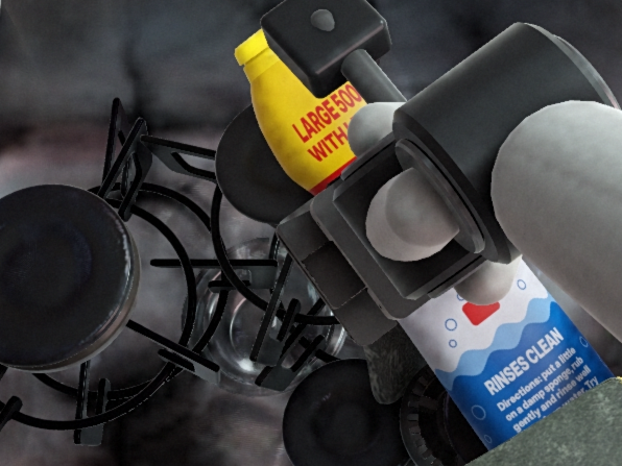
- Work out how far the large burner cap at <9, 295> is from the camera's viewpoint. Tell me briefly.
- About 803 mm from the camera.
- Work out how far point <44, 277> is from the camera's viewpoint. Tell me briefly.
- About 803 mm from the camera.
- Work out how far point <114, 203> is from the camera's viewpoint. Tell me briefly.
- About 882 mm from the camera.
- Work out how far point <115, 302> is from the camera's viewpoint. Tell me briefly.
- About 789 mm from the camera.
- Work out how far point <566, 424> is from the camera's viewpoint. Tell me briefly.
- About 672 mm from the camera.
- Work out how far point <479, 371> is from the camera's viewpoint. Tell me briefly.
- About 761 mm from the camera.
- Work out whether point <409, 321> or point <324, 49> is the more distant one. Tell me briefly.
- The farther one is point <409, 321>.
